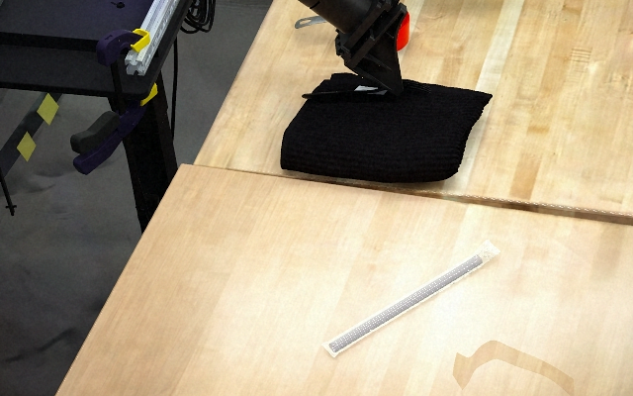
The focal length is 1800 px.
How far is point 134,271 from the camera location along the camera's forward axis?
6.795ft

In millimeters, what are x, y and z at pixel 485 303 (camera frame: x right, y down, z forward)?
(186, 116, 1989)

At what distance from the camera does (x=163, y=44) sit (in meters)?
2.515

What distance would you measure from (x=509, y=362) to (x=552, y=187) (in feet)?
0.961

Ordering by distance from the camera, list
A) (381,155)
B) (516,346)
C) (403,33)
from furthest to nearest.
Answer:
(403,33) > (381,155) > (516,346)

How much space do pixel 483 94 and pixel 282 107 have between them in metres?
0.258

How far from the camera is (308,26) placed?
2.415 meters

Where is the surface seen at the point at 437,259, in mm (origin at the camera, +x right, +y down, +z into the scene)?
(138, 70, 2049)

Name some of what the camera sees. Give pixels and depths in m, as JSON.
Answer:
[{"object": "black fork", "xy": [307, 95], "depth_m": 2.226}, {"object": "long thin packet", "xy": [457, 271], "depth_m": 2.014}, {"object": "black folded cloth", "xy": [392, 128], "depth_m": 2.177}]

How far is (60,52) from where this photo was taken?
2.525 m

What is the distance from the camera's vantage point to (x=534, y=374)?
6.241 ft

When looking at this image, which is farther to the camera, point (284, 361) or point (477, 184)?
point (477, 184)

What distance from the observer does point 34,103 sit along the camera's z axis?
12.775 ft

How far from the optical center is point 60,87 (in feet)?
8.100

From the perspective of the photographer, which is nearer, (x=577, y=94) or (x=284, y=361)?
(x=284, y=361)

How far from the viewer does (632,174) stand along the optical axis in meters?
2.137

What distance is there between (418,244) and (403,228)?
0.110 feet

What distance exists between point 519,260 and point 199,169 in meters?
0.422
